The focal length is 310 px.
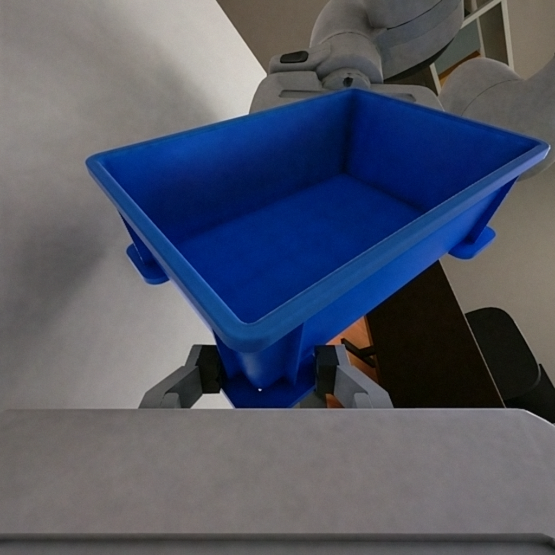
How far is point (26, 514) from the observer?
0.261 feet

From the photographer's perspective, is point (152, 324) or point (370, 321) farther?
point (370, 321)

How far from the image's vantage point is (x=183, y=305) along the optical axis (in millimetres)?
273

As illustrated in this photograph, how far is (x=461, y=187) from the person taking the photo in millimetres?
238

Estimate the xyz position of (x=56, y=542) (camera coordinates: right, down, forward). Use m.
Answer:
(-0.054, 0.065, 0.076)

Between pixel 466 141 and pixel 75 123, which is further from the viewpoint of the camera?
pixel 75 123

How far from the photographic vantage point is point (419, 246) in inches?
6.50

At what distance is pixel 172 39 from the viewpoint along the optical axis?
45.2 centimetres

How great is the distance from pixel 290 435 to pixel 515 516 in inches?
2.38

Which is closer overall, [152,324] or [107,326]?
[107,326]

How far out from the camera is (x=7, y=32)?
0.768 feet

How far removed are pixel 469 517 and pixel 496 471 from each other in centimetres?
1.8

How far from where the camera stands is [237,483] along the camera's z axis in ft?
0.283

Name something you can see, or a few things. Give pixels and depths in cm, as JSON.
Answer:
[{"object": "blue container", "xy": [262, 234], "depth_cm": 24.3}]

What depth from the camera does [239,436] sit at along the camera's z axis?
0.099 meters

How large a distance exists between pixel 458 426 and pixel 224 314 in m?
0.084

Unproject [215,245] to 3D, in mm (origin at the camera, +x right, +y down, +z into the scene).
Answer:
(-46, -24, 234)

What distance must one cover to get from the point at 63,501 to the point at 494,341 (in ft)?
5.901
